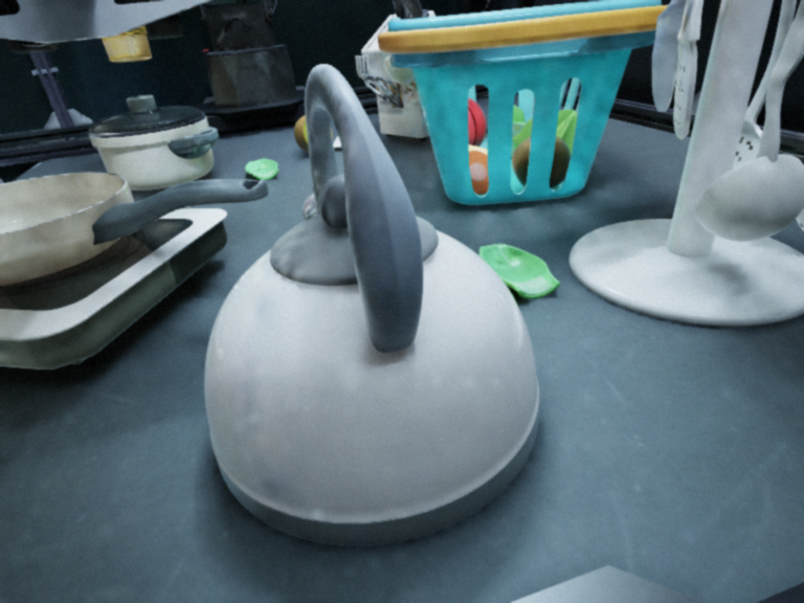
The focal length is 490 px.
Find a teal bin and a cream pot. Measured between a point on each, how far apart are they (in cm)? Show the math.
Teal bin: at (579, 47), depth ≈ 30.4 cm
Cream pot: at (158, 170), depth ≈ 49.3 cm
Difference in the image plane ≈ 35.4 cm
Depth difference = 49.3 − 30.4 = 18.9 cm
Total distance = √(difference in the image plane² + depth difference²) = √(35.4² + 18.9²) = 40.1 cm
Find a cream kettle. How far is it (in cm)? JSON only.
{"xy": [353, 447], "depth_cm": 13.4}
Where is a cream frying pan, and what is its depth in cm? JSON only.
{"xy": [59, 229], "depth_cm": 24.1}
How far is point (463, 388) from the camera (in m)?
0.14
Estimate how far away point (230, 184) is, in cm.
24.5
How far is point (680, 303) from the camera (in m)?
0.23
